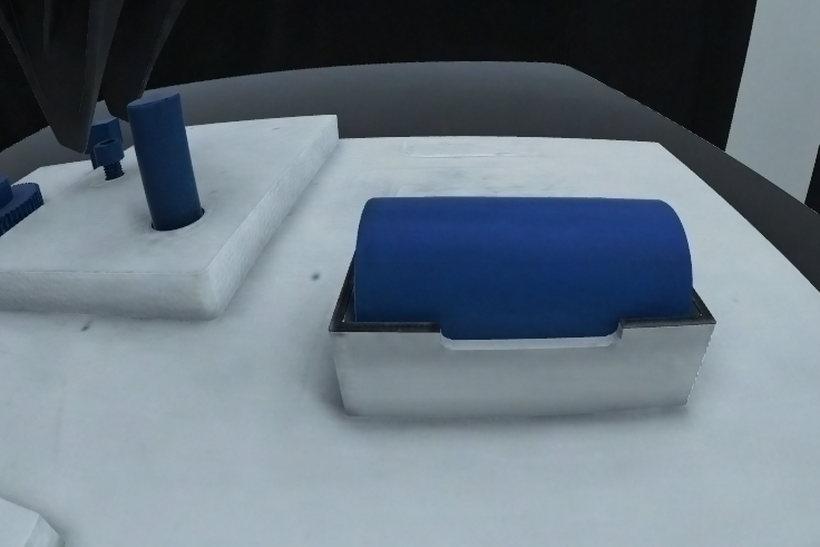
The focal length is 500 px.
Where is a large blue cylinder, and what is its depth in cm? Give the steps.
Location: (472, 291)
Opposite edges: (354, 267), (691, 267)
Apparent size = 691 − 354 = 337 px
Actual size ≈ 5.7 cm
Distance from the camera = focal length × actual size / apparent size = 500 × 5.7 / 337 = 8.5 cm
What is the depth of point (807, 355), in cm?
9.9
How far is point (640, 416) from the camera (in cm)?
8.7
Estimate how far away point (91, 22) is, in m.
0.106
